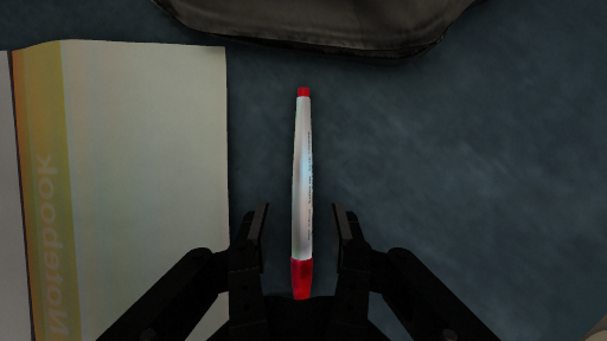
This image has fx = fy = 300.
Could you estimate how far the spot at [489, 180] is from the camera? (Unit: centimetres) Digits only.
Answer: 21.0
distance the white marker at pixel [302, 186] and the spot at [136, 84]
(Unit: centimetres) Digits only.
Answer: 12.6
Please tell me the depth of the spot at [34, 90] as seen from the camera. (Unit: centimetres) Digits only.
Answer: 19.9
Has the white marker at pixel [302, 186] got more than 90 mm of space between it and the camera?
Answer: yes
